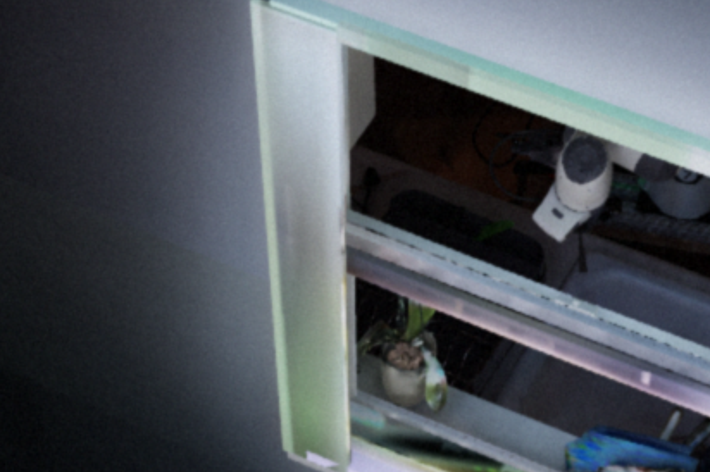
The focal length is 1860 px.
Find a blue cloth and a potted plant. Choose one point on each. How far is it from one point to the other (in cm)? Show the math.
Blue cloth: pixel (614, 450), depth ≈ 284.4 cm
Potted plant: pixel (409, 357), depth ≈ 282.5 cm
Offset across the image ≈ 34.4 cm
Depth offset = 284.4 - 282.5 = 1.9 cm
Total distance = √(offset across the image² + depth offset²) = √(34.4² + 1.9²) = 34.5 cm
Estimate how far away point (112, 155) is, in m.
2.541
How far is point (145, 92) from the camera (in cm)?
240.5
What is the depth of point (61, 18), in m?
2.370
